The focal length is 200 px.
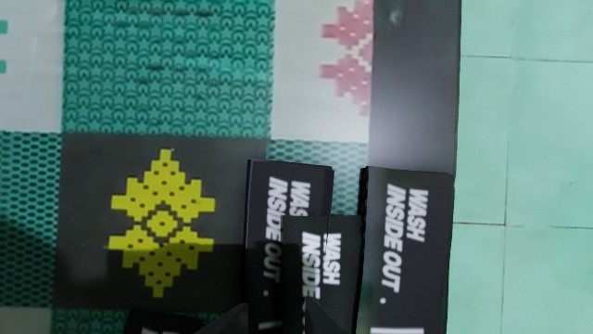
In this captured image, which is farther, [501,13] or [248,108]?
[501,13]

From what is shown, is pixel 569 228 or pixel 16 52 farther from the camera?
pixel 569 228

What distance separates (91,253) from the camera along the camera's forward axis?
0.11m

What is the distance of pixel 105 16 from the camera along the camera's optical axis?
108mm

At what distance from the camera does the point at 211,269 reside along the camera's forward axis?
10.8cm

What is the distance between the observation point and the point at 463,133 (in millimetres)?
359

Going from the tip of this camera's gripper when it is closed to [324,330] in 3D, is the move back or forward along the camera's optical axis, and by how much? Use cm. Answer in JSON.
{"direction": "back", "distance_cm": 3.4}

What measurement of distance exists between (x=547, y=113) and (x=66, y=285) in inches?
25.60

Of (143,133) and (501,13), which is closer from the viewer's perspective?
(143,133)

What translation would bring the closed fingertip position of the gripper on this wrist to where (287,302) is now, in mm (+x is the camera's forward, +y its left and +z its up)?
(13, -4, -4)

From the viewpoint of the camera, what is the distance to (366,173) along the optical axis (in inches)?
4.04

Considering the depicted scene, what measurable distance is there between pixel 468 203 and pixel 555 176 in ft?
0.54

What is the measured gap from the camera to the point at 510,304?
1.175 feet

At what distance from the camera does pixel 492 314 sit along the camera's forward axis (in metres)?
0.36

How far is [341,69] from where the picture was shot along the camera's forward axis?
0.354 ft

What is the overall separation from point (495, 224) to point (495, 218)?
0.033ft

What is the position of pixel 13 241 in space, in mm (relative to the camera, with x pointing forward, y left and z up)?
(108, 154, -41)

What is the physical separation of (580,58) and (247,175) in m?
0.63

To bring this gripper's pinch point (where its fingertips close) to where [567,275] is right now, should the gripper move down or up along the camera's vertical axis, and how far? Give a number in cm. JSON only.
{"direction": "down", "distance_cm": 13.4}

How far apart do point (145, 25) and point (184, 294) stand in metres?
0.15

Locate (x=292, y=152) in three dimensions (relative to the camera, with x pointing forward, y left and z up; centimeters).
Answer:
(10.8, 0.2, 0.8)

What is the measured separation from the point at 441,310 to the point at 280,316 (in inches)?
3.42

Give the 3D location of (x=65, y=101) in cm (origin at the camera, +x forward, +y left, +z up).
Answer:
(10.8, 12.6, 3.6)

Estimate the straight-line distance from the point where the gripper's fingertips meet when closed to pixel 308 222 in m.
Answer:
0.04

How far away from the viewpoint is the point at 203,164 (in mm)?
108
